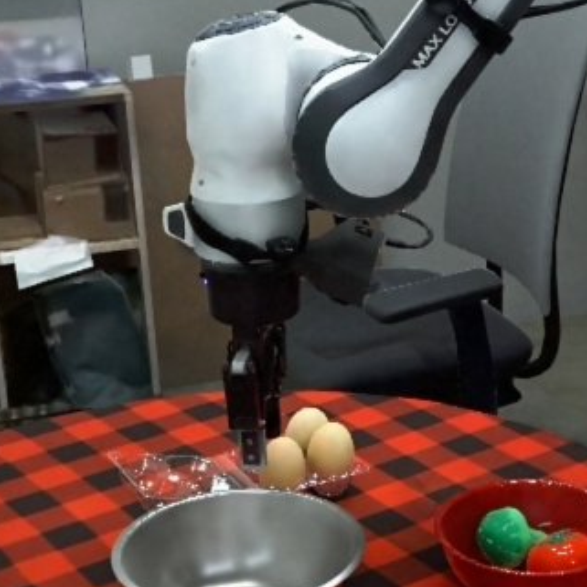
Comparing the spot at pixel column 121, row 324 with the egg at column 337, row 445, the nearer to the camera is the egg at column 337, row 445.
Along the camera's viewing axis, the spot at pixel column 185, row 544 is forty-six inches out.
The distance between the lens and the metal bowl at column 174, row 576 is forty-five inches.
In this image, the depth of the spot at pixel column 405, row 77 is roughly thirty-seven inches.
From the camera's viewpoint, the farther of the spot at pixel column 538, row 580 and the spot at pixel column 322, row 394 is the spot at pixel column 322, row 394.
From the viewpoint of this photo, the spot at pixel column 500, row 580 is forty-two inches away.
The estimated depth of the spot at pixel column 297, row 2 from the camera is forty-three inches.
